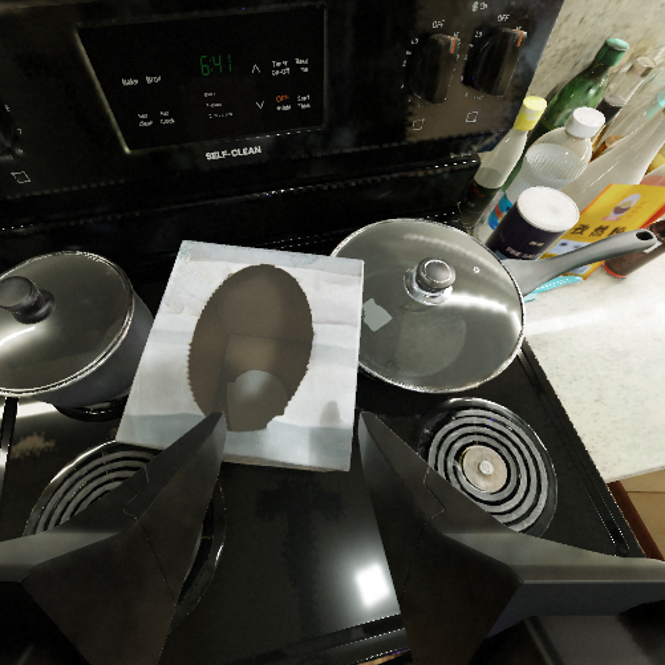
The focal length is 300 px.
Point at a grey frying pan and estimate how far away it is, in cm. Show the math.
Position in the image: (540, 271)
Endpoints: (513, 278), (652, 246)
Size in the image = sqrt((652 - 513)**2 + (278 - 246)**2) = 143 px
Actual size ~ 18.3 cm
Distance from the camera = focal length * actual size / size in the image = 300 * 18.3 / 143 = 38.4 cm
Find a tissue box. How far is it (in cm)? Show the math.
Position in the image: (207, 348)
Endpoints: (146, 344), (356, 367)
Size in the image = sqrt((356 - 146)**2 + (367 - 344)**2) = 211 px
Actual size ~ 11.1 cm
Distance from the camera = focal length * actual size / size in the image = 300 * 11.1 / 211 = 15.8 cm
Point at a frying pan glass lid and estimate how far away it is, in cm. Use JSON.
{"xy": [433, 336], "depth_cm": 34.9}
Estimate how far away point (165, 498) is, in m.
0.072
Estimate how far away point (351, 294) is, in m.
0.168
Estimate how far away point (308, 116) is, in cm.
34.6
